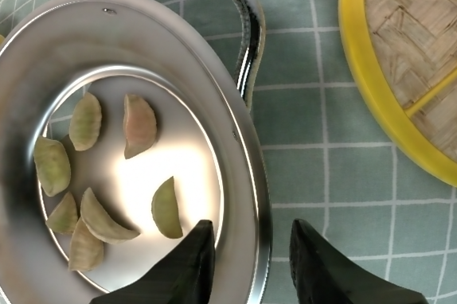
Prompt: What's the horizontal offset of the green dumpling at (47, 162) from the tool tip in this view in inches?
Response: 6.8 left

Prompt: how far should the hand go to the side and up or down to be in front of the dumpling at (141, 132)
Use inches.
Response: 3.0 left and 1.1 up

Prompt: Left or right: where is the white dumpling at (100, 227) relative to the jaws?
Response: left

Prompt: The bamboo steamer lid at (427, 13): nearer than 3.1 inches to the end effector's fingertips? Return a boolean.
Response: False

Prompt: camera to the dumpling at (141, 132) distance pls
Use inches. Number only.
Response: 7.1

Prompt: What is the current distance between the fingertips and the point at (158, 49) in inches? Number only.
Response: 5.2

Prompt: Measure how far the point at (290, 192) is from the gripper's fingertips. Use inches. Number only.
Response: 2.8

